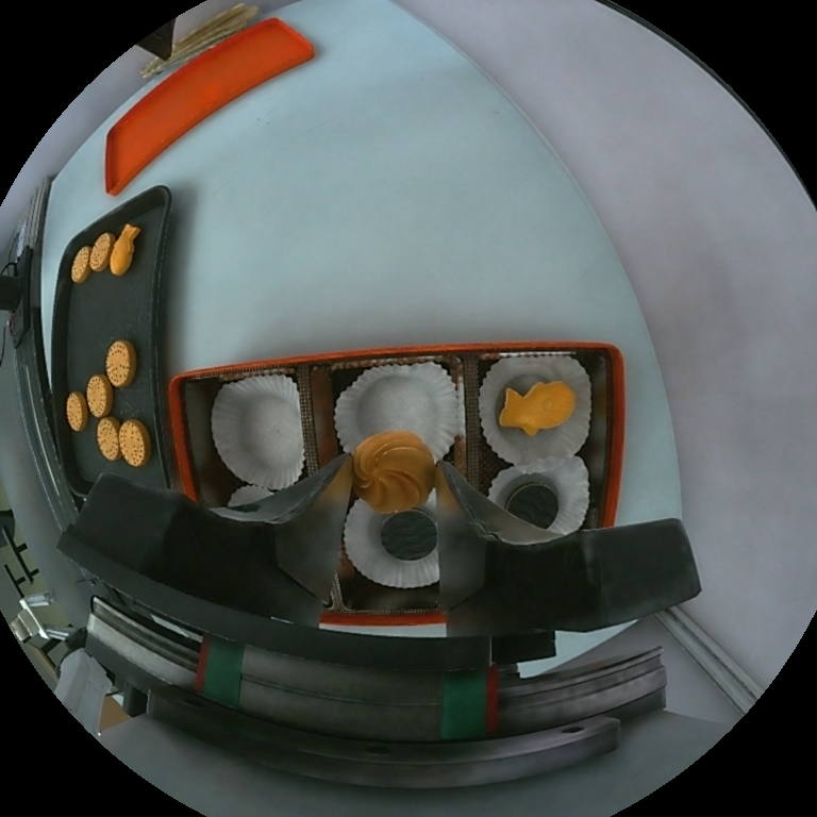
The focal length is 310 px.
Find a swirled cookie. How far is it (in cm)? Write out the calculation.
Location: (403, 480)
Edge pixels: (352, 477), (435, 465)
Size in pixels = √((435 − 352)² + (477 − 465)²) = 84 px
Real size ≈ 3.9 cm
Depth = focal length × real size ÷ size in pixels = 310 × 3.9 ÷ 84 = 14.4 cm
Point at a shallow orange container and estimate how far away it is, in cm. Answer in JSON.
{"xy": [194, 124], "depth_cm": 20.1}
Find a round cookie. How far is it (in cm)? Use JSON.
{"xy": [138, 443], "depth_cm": 23.2}
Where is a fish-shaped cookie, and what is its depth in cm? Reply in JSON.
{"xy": [549, 409], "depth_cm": 21.2}
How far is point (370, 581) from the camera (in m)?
0.246
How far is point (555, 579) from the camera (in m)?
0.036
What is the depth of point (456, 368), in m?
0.207
